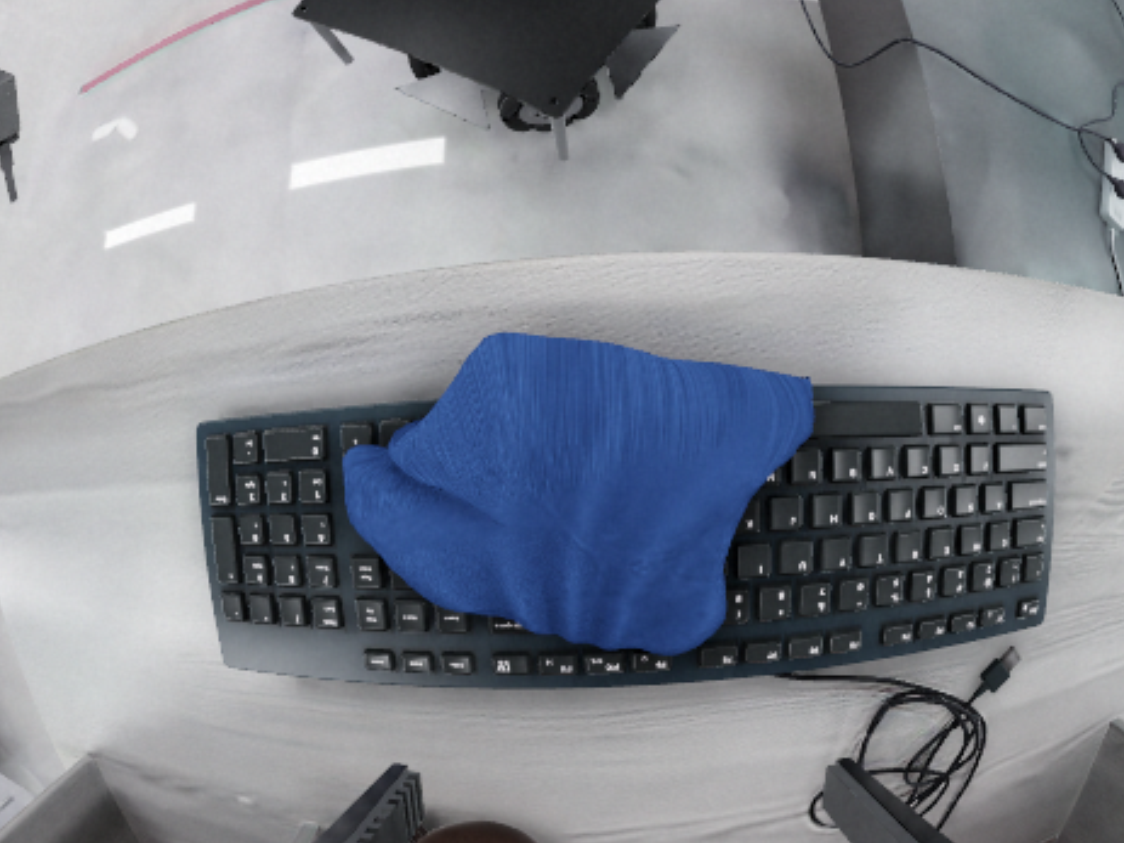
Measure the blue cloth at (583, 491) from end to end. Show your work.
Real span: about 15.8 cm
Edges: (347, 451), (740, 519)
Span in the image = sqrt((740 - 347)^2 + (519 - 451)^2) = 399 px
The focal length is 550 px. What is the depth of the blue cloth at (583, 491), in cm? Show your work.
Depth = focal length * real span / span in the image = 550 * 15.8 / 399 = 21.8 cm
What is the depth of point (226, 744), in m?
0.273
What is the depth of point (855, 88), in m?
0.781
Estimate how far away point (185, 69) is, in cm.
80.1
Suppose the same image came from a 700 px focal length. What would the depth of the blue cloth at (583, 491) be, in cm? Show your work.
Depth = focal length * real span / span in the image = 700 * 15.8 / 399 = 27.7 cm
